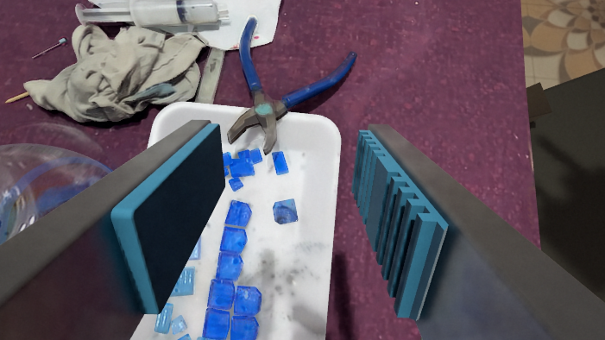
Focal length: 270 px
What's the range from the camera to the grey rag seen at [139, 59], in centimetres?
23 centimetres
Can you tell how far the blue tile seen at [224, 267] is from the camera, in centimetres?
21 centimetres
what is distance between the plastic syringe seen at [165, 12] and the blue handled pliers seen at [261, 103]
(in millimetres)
133 millimetres
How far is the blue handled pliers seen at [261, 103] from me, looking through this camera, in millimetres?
218 millimetres
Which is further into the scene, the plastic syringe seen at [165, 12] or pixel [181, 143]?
the plastic syringe seen at [165, 12]
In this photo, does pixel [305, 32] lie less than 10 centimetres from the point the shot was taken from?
no
